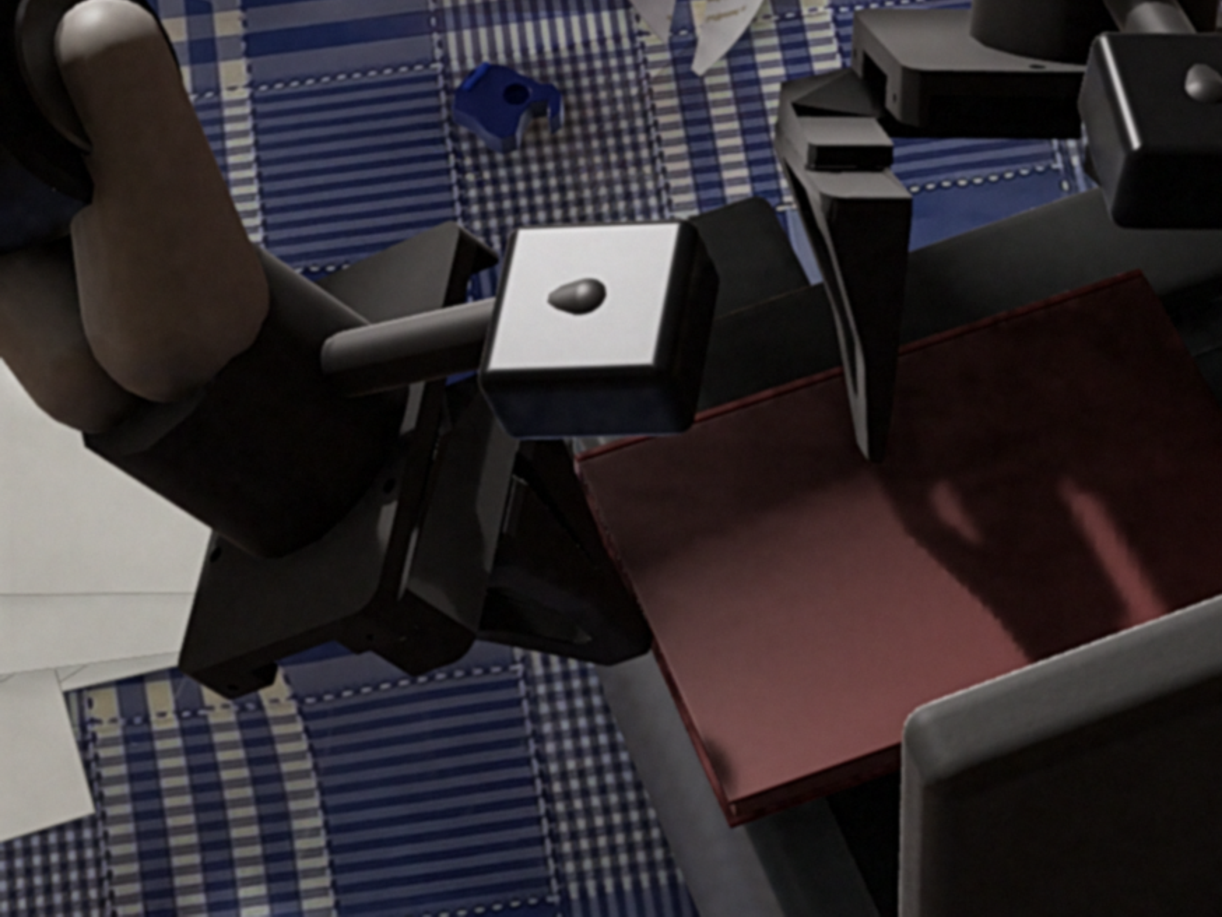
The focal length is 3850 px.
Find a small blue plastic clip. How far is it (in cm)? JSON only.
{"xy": [501, 90], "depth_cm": 122.4}
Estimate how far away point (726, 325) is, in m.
0.983
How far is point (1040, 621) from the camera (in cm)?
89.5
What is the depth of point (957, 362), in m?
0.940
